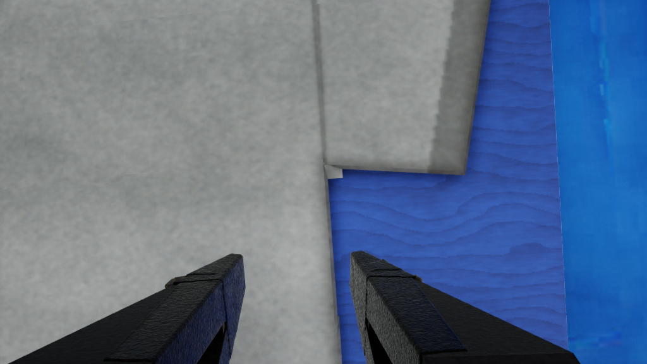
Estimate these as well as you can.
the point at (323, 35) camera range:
24.0 cm
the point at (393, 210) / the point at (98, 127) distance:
12.2 cm
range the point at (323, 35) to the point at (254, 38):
2.8 cm
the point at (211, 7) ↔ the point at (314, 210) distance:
9.2 cm
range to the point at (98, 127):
24.4 cm
